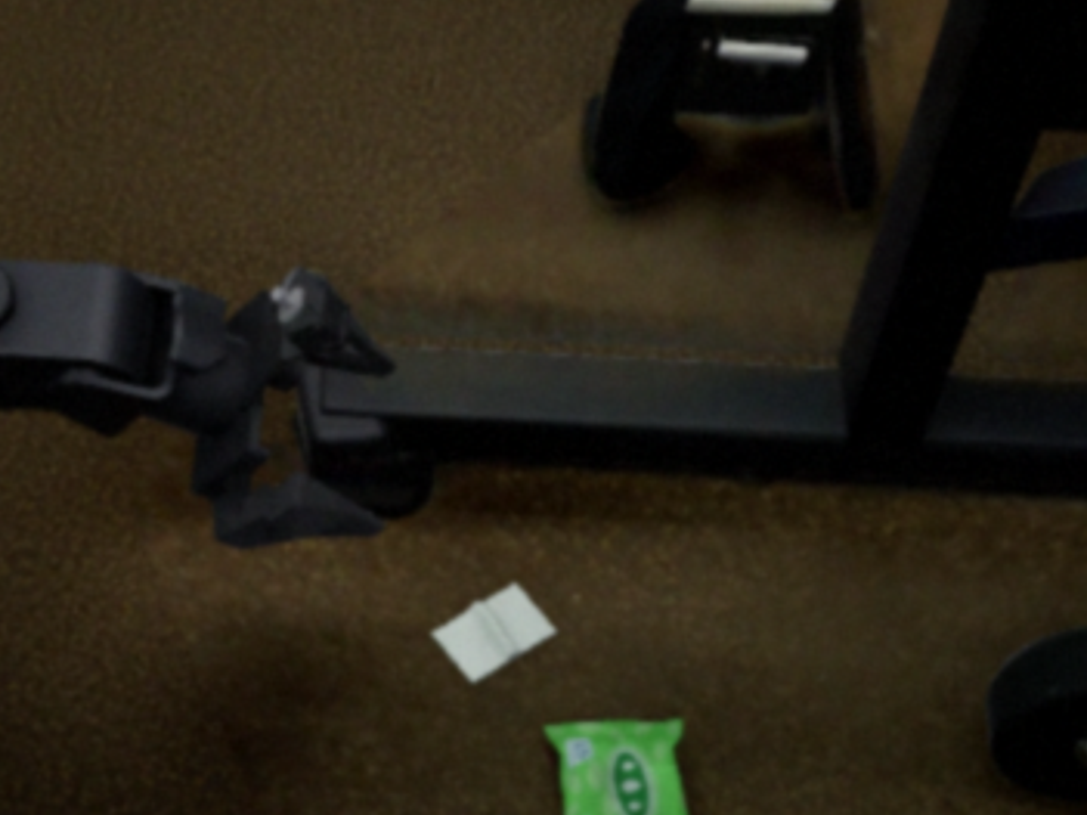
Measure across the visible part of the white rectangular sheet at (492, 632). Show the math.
Actual span ≈ 7.7 cm
Opposite edges: (452, 659), (535, 604)
Apparent span = √((535 − 452)² + (659 − 604)²) = 100 px
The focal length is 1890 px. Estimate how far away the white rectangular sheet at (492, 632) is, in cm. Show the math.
Distance = focal length × actual span / apparent span = 1890 × 7.7 / 100 = 145.5 cm
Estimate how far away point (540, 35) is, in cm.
178.9
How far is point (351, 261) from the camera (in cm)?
161.2
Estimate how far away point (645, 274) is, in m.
1.601
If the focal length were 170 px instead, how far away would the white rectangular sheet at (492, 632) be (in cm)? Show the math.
Distance = focal length × actual span / apparent span = 170 × 7.7 / 100 = 13.1 cm
